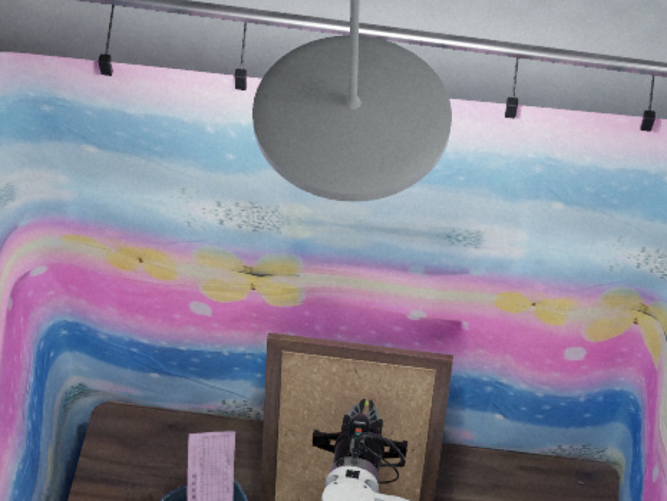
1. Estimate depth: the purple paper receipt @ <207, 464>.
2.17 m.
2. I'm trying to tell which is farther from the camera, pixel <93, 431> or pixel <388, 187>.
Pixel <93, 431>, it's more distant.
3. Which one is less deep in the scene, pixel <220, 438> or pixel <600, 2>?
Pixel <600, 2>, it seems.
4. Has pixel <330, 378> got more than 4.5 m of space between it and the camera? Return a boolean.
false
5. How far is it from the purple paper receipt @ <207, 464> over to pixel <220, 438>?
0.05 m
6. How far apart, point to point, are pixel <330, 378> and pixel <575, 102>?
Looks like 0.60 m.
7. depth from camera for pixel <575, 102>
I'd estimate 2.07 m.
